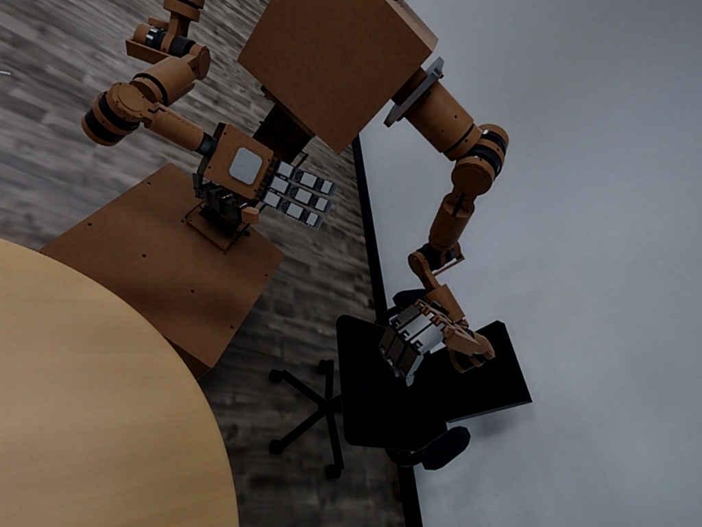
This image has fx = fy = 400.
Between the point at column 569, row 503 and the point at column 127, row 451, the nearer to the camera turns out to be the point at column 127, row 451.
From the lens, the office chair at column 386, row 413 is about 1.37 metres away.
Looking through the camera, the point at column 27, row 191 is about 1.46 metres away.
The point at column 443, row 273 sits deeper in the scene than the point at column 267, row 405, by 0.46 metres.
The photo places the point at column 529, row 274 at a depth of 1.70 metres.
